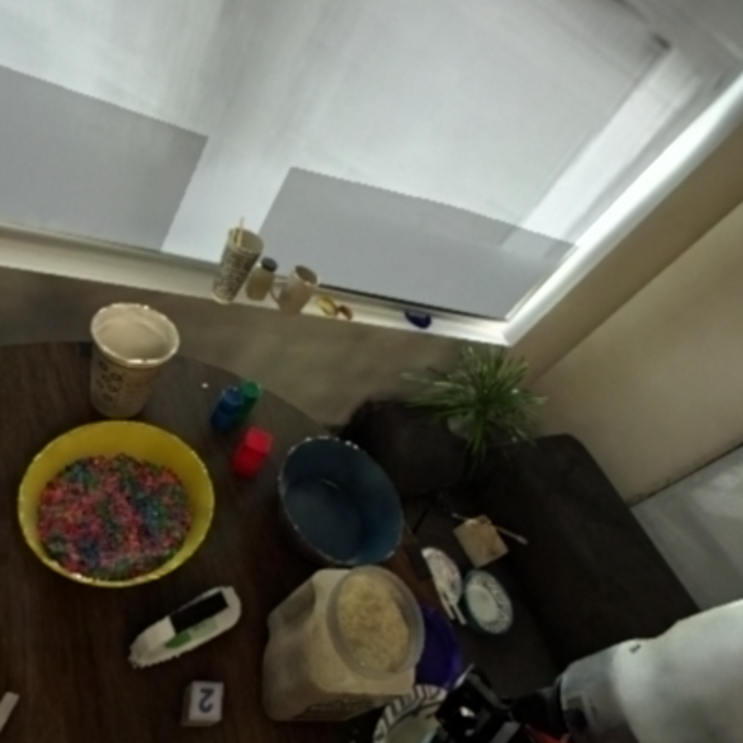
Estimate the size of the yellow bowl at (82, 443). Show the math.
True size ≈ 16.7 cm
Edge pixels: (116, 422), (116, 586)
Apparent size = 586 − 422 = 164 px
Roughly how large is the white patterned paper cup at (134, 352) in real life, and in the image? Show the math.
True size ≈ 13.5 cm
Edge pixels: (134, 304), (134, 414)
Apparent size = 414 − 304 = 110 px
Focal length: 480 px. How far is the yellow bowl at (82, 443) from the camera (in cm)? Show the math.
Depth = focal length × true size / apparent size = 480 × 16.7 / 164 = 48.9 cm
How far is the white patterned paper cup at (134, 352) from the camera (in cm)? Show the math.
Depth = focal length × true size / apparent size = 480 × 13.5 / 110 = 58.9 cm
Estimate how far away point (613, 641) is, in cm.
136.4
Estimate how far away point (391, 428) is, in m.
1.631
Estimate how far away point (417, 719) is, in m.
0.517
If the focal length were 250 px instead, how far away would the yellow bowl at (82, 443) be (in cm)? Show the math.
Depth = focal length × true size / apparent size = 250 × 16.7 / 164 = 25.5 cm
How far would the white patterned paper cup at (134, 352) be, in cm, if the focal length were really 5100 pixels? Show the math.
Depth = focal length × true size / apparent size = 5100 × 13.5 / 110 = 625.9 cm
